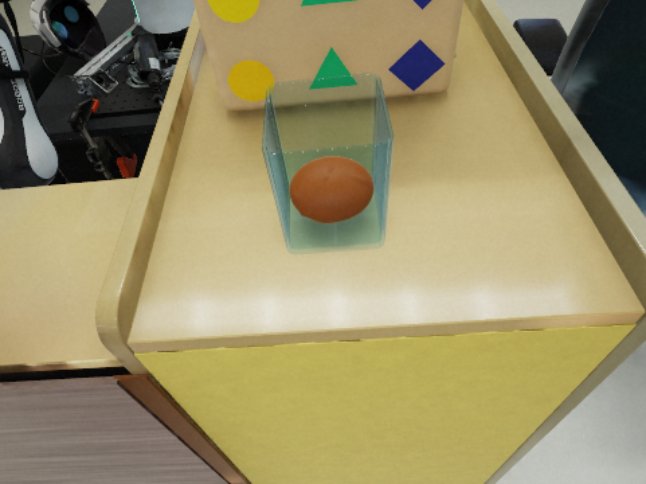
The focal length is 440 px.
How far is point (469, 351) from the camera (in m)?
0.240
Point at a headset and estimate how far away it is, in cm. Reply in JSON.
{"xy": [65, 32], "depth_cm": 103.0}
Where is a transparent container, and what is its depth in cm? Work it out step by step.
Pixel: (310, 125)
Edges: (321, 78), (338, 251)
Span in the image = √((338 − 321)² + (251 − 78)²) = 174 px
Actual span ≈ 9.4 cm
Distance from the camera = focal length × actual span / span in the image = 440 × 9.4 / 174 = 23.8 cm
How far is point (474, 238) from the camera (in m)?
0.250
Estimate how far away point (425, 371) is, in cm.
26.0
